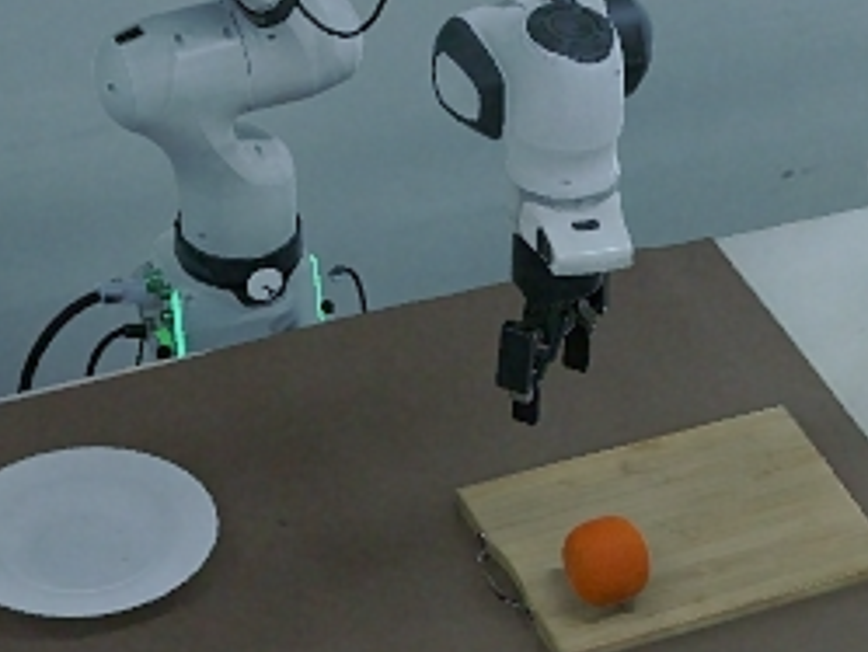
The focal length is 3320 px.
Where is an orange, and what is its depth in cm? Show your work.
Position in the image: (601, 566)
Endpoints: (586, 519), (626, 599)
Size in the image = √((626 - 586)² + (599 - 519)²) = 89 px
Actual size ≈ 7.5 cm
Depth = focal length × actual size / size in the image = 3320 × 7.5 / 89 = 279.8 cm
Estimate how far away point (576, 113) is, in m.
2.544
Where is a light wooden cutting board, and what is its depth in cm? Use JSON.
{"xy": [758, 472], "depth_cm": 300.6}
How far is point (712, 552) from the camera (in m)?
2.913
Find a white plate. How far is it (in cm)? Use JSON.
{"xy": [127, 552], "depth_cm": 286.7}
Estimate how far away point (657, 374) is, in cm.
313.5
